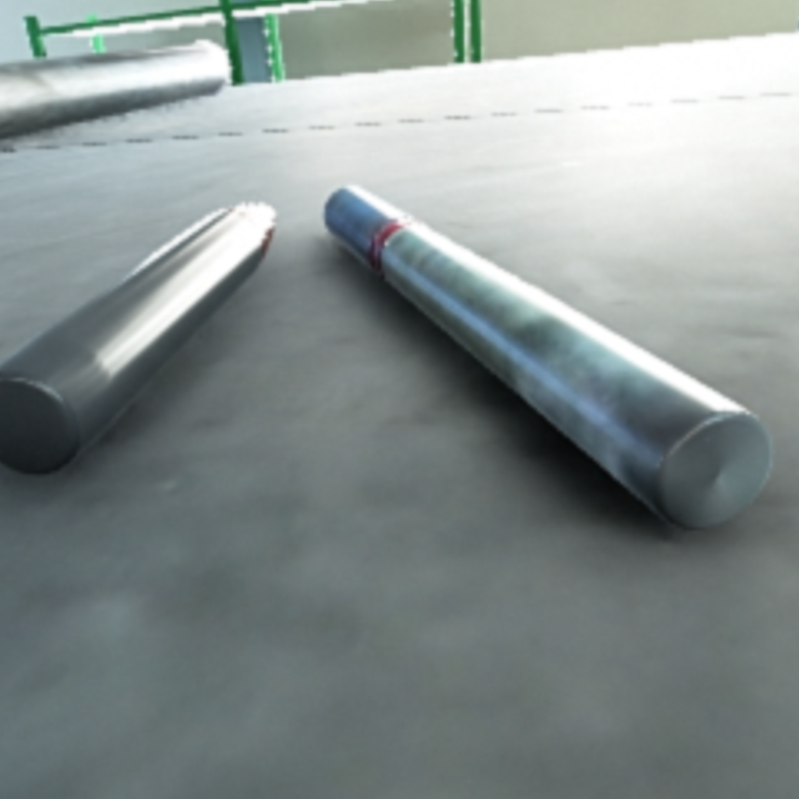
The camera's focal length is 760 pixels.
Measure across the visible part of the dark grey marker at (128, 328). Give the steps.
Real size: about 1.5 cm
Endpoints: (97, 291), (162, 369)
Size in pixels = sqrt((162 - 97)^2 + (369 - 291)^2) = 102 px
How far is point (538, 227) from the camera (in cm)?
18.9
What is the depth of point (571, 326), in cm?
9.3
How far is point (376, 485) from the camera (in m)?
0.089
